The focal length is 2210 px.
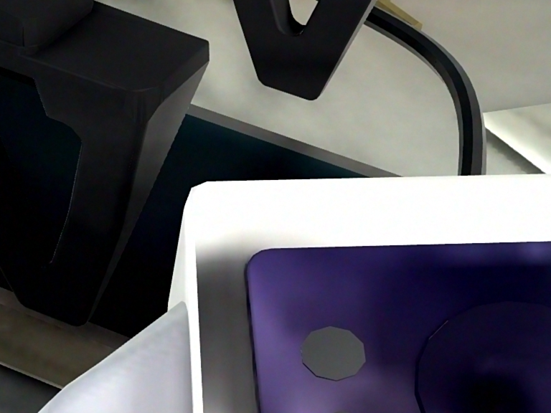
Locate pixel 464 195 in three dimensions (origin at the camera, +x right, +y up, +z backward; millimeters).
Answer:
(22, 1, -256)

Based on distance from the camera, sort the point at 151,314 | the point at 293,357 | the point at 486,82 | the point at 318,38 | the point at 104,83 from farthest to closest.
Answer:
the point at 486,82 → the point at 318,38 → the point at 151,314 → the point at 104,83 → the point at 293,357

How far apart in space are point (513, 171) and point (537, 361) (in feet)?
0.892

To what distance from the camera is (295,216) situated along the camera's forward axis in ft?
0.827

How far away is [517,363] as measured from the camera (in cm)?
23.8

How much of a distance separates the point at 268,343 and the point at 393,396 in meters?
0.015

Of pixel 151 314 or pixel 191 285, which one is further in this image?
pixel 151 314

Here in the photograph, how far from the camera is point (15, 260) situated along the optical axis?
408 mm

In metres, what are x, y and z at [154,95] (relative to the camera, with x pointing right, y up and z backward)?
(-0.019, 0.018, -0.349)

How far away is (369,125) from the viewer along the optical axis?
521 mm

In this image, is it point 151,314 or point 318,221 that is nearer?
point 318,221

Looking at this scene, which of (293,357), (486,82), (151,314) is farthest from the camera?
(486,82)

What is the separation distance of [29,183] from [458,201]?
8.74 inches

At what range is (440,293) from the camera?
0.245 meters

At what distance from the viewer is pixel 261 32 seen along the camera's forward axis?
477 mm

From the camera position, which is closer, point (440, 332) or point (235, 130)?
point (440, 332)

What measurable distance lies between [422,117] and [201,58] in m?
0.172

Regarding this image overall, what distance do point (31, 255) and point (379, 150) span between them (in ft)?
0.424

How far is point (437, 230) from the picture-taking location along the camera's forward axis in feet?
0.827

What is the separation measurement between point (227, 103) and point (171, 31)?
164 millimetres

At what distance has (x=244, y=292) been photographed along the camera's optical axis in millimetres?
245

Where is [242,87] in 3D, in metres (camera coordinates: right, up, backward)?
(-0.008, 0.029, -0.532)

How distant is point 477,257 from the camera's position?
0.249 m
